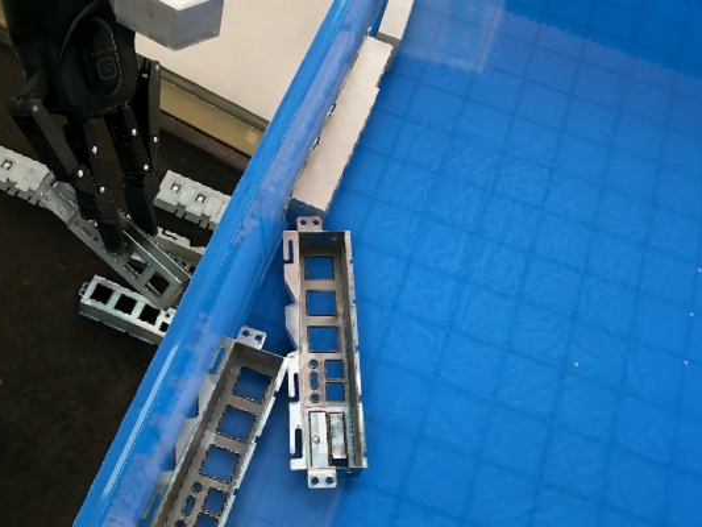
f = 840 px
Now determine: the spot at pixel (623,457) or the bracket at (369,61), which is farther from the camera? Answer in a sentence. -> Of the pair the spot at pixel (623,457) and the bracket at (369,61), the one farther out is the bracket at (369,61).
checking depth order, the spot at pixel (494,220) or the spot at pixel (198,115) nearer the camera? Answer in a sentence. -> Between the spot at pixel (494,220) and the spot at pixel (198,115), the one closer to the camera is the spot at pixel (494,220).
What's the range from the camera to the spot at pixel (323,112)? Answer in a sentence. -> The distance from the camera to the spot at pixel (323,112) is 46.5 cm.
